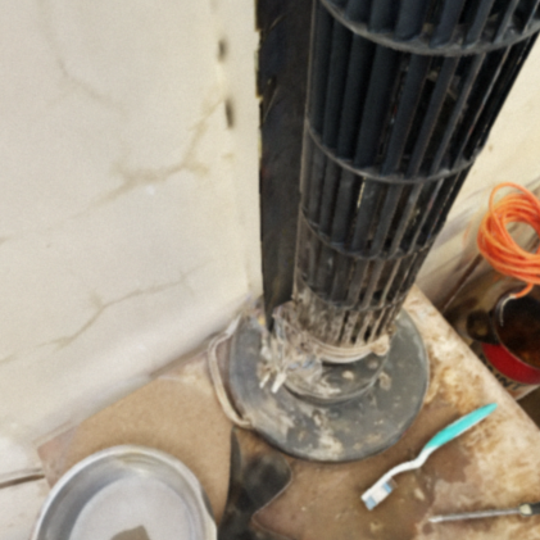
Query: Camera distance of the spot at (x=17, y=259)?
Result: 42.3 centimetres.
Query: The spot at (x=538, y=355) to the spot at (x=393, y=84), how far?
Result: 130.9 centimetres.
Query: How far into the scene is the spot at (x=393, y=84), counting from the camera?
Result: 20.5 centimetres.
